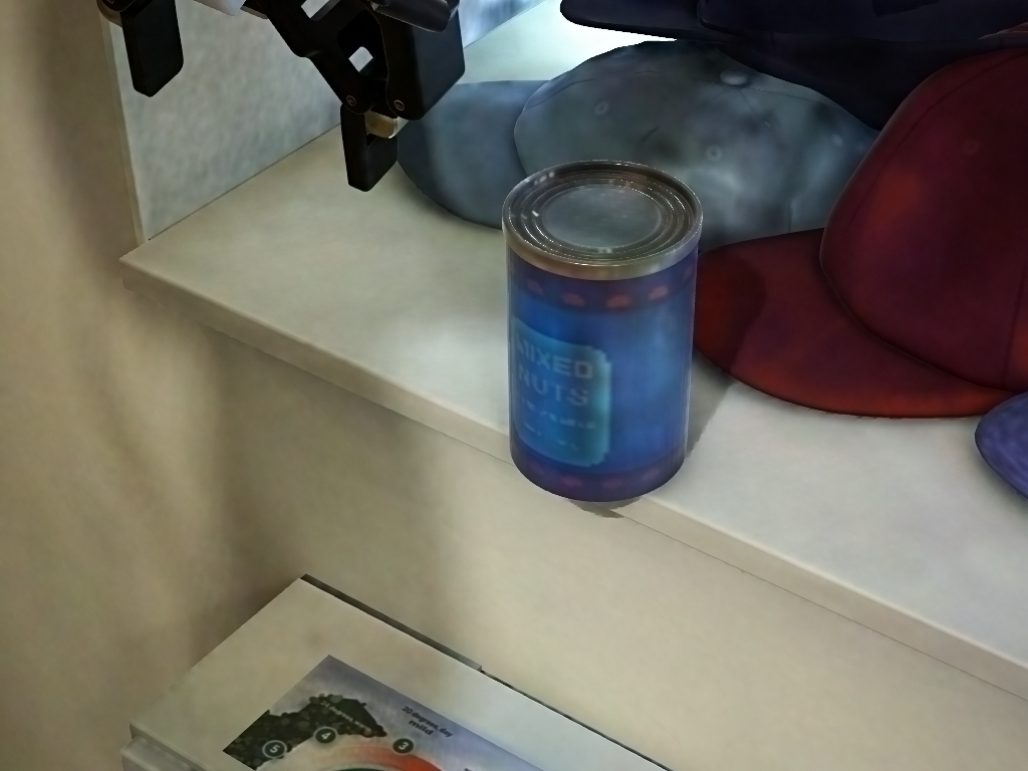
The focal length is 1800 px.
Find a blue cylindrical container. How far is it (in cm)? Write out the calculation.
Location: (578, 420)
Endpoints: (507, 382), (690, 384)
Apparent size = √((690 − 507)² + (384 − 382)²) = 183 px
Actual size ≈ 7.2 cm
Distance from the camera = focal length × actual size ÷ apparent size = 1800 × 7.2 ÷ 183 = 70.8 cm
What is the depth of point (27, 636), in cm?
119.2
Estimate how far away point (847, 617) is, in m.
0.687
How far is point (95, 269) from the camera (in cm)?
91.7
